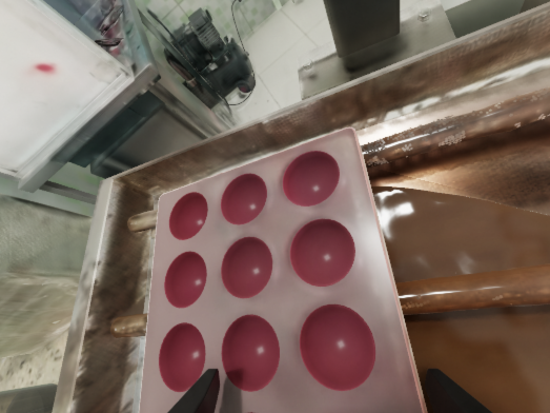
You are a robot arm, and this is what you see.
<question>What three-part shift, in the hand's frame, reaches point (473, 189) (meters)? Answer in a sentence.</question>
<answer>You'd move 0.10 metres to the right, 0.07 metres up and 0.07 metres forward.</answer>
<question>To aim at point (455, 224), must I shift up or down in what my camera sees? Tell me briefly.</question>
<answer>Up in the wrist-cam view.</answer>
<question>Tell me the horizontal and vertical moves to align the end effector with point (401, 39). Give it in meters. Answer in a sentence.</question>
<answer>The offset is 0.09 metres to the right and 0.20 metres up.</answer>
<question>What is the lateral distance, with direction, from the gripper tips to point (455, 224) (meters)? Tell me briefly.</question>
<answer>Around 0.08 metres to the right.</answer>
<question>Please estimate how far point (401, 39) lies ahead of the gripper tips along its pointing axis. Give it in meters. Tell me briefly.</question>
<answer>0.20 metres or so.</answer>
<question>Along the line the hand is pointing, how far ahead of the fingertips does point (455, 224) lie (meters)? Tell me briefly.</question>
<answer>Roughly 0.06 metres.</answer>
